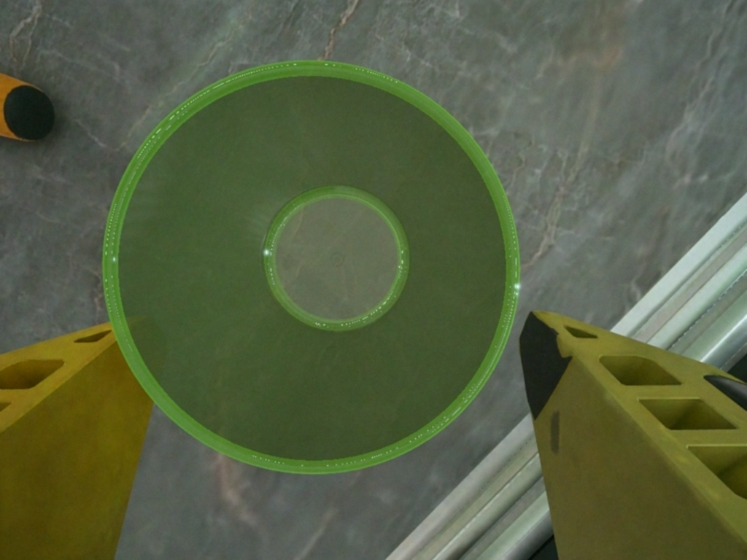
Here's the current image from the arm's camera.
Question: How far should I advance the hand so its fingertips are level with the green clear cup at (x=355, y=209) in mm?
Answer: 71 millimetres

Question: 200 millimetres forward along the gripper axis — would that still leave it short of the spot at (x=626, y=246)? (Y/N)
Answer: N

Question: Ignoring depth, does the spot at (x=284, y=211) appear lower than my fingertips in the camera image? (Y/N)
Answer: N

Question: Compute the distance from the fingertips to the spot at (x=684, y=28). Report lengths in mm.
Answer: 194 millimetres

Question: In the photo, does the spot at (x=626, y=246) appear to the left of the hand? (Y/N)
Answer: N

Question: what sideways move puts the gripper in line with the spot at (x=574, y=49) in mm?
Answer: 92 millimetres to the right

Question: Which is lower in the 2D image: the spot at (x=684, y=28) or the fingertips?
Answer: the fingertips

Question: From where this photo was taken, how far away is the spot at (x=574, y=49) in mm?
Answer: 166 millimetres

